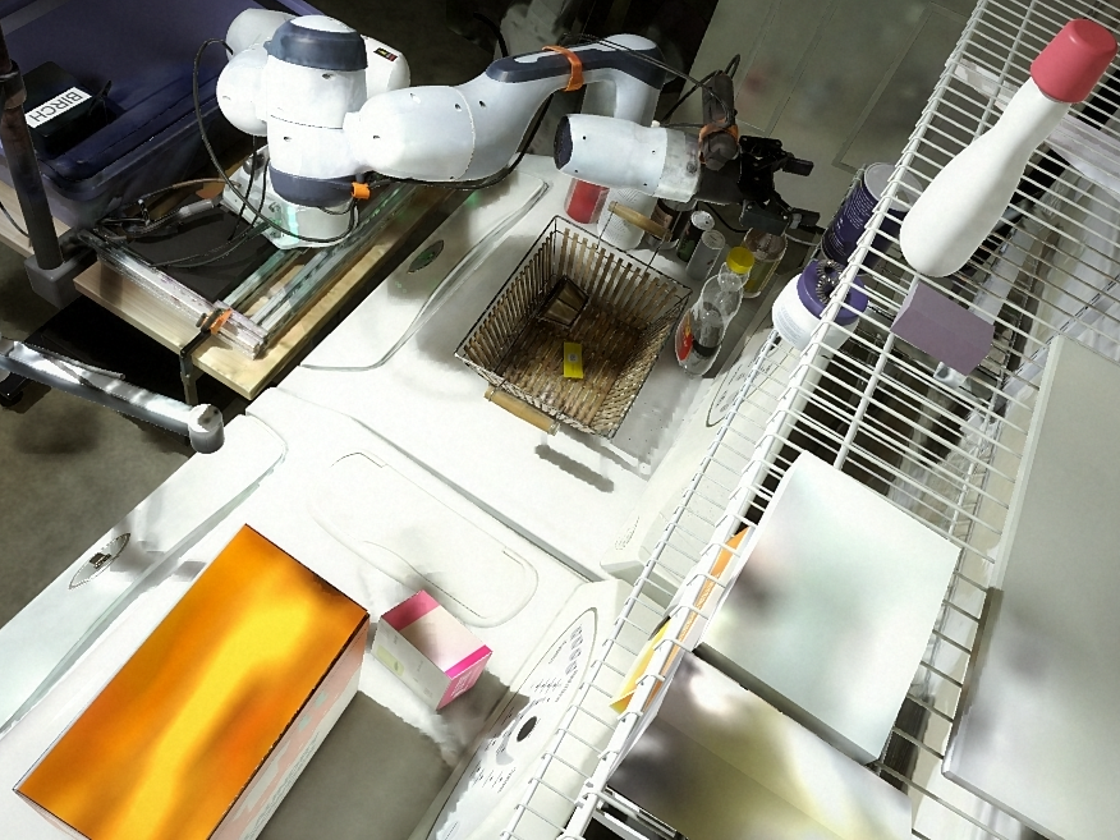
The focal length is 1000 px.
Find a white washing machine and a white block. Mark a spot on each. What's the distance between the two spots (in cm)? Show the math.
White washing machine: at (463, 558), depth ≈ 132.6 cm
White block: at (845, 563), depth ≈ 63.1 cm
Offset in the image plane ≈ 37.2 cm
Depth offset = 132.6 - 63.1 = 69.5 cm
Distance = sqrt(offset in the image plane^2 + depth offset^2) = sqrt(37.2^2 + 69.5^2) = 78.8 cm
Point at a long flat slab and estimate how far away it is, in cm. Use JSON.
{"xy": [1079, 460], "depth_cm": 75.9}
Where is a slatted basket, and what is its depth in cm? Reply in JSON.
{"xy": [664, 234], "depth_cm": 159.2}
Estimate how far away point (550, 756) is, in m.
0.922
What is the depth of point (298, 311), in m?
1.648
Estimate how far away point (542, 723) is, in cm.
112.6
